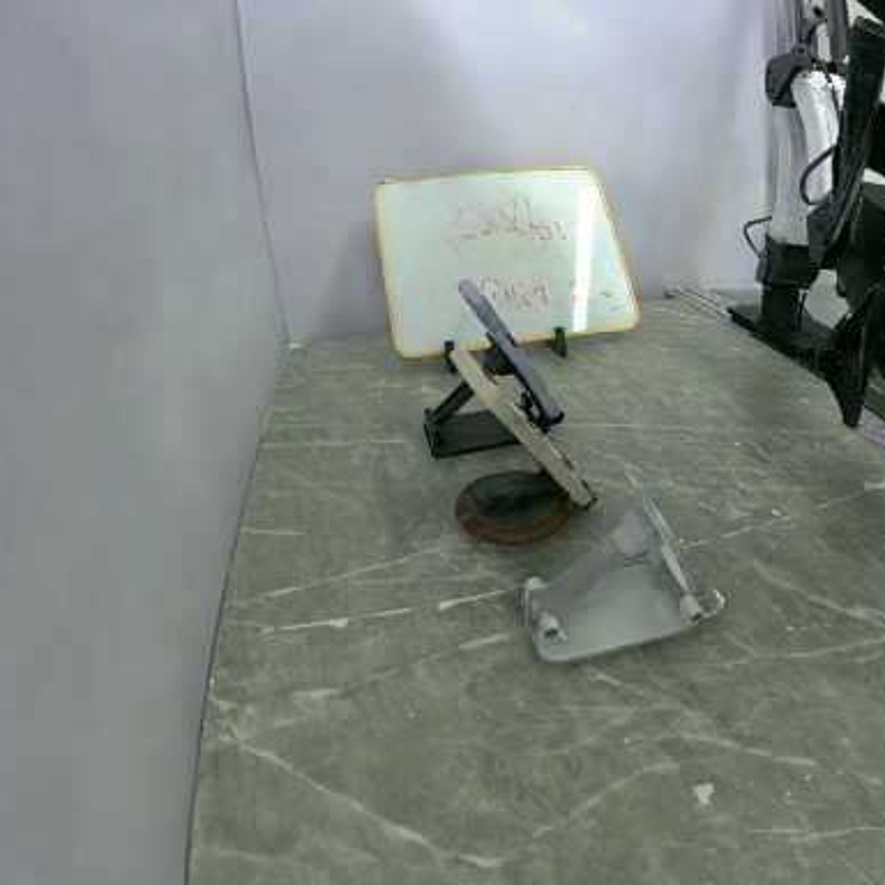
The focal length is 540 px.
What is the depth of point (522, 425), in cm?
35.9
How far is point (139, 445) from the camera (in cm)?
30.1
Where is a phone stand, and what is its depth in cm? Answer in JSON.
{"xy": [528, 510], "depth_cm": 42.7}
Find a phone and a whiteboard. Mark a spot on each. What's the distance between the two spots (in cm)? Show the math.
Phone: at (489, 321), depth: about 45.9 cm
Whiteboard: at (568, 250), depth: about 73.8 cm
Difference in the image plane: about 21.7 cm
Depth difference = 73.8 - 45.9 = 27.9 cm
Distance = sqrt(difference in the image plane^2 + depth difference^2) = sqrt(21.7^2 + 27.9^2) = 35.3 cm
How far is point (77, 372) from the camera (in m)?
0.23
